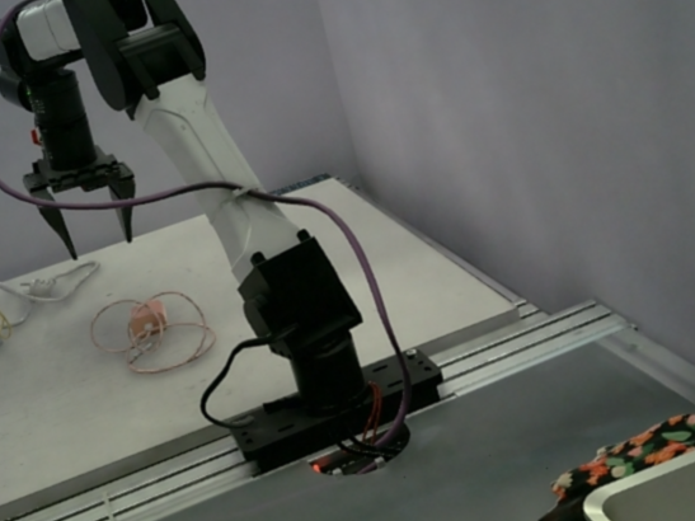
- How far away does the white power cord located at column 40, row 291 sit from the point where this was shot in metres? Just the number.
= 1.62
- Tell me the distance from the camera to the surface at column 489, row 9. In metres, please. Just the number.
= 1.21
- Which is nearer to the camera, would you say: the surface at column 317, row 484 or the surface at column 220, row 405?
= surface at column 317, row 484
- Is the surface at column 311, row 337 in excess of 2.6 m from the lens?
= no
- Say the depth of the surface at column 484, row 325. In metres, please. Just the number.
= 1.23
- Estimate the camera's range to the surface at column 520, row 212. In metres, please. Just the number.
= 1.32
